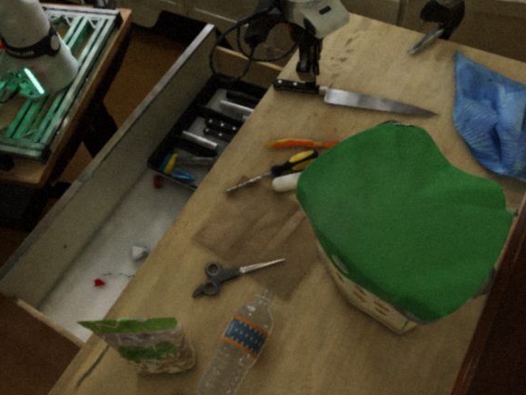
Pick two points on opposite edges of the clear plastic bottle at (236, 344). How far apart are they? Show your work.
Real size ≈ 6.4 cm
Edge pixels: (221, 336), (258, 356)
Apparent size = √((258 - 221)² + (356 - 336)²) = 42 px
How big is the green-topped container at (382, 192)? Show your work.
Real size ≈ 26.8 cm
Edge pixels: (360, 132), (462, 305)
Apparent size = √((462 - 360)² + (305 - 132)²) = 201 px
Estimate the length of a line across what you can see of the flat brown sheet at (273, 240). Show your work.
Real size ≈ 20.7 cm
Edge pixels: (219, 205), (311, 265)
Apparent size = √((311 - 219)² + (265 - 205)²) = 110 px
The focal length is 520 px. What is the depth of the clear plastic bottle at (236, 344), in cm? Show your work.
Distance from the camera = focal length · real size / apparent size = 520 · 6.4 / 42 = 79.2 cm
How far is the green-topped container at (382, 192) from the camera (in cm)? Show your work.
Distance from the camera = focal length · real size / apparent size = 520 · 26.8 / 201 = 69.3 cm
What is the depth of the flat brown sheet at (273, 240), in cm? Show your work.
Distance from the camera = focal length · real size / apparent size = 520 · 20.7 / 110 = 97.9 cm
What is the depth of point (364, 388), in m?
0.785
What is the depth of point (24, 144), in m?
1.234
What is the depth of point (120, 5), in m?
2.395
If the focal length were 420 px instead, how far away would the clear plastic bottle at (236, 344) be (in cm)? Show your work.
Distance from the camera = focal length · real size / apparent size = 420 · 6.4 / 42 = 64.0 cm
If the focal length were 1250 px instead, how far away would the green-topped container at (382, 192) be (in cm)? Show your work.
Distance from the camera = focal length · real size / apparent size = 1250 · 26.8 / 201 = 166.7 cm
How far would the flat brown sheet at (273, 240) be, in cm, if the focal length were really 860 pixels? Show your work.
Distance from the camera = focal length · real size / apparent size = 860 · 20.7 / 110 = 161.8 cm
